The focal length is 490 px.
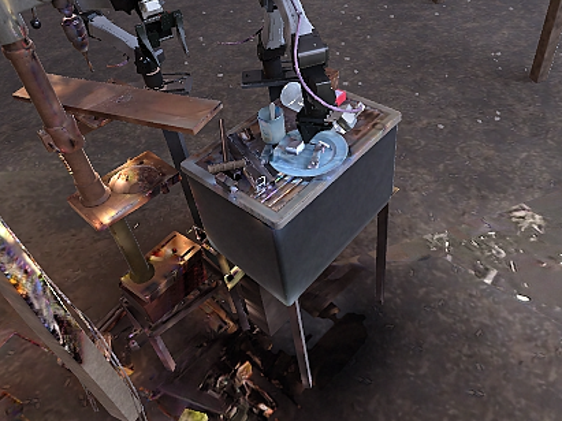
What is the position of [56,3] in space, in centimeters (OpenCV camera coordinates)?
(-53.7, -49.7, 120.2)

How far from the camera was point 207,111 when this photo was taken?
125.0cm

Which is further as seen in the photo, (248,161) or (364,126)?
(364,126)

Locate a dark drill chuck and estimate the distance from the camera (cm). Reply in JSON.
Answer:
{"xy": [69, 25], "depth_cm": 123.5}

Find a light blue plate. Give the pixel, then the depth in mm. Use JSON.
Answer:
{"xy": [282, 166], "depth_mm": 1292}

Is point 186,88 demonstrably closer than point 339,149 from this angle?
No

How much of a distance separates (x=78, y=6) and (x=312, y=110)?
87.2 cm

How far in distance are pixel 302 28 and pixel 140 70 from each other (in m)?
0.662

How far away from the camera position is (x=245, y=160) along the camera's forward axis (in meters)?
1.309

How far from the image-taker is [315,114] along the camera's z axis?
4.120 ft

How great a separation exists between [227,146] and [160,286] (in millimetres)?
678

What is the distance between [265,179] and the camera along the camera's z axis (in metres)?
1.244

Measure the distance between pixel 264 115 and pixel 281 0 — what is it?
0.310m

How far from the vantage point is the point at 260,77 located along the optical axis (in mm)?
1641

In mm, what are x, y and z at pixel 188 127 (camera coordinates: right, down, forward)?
(-227, -203, 1208)

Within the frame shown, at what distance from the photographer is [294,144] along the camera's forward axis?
1.334 m

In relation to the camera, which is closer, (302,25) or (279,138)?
(302,25)

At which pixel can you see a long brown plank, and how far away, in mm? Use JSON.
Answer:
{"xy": [126, 97], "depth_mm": 1362}

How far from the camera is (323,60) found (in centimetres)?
117.7

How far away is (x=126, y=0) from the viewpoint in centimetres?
143.3
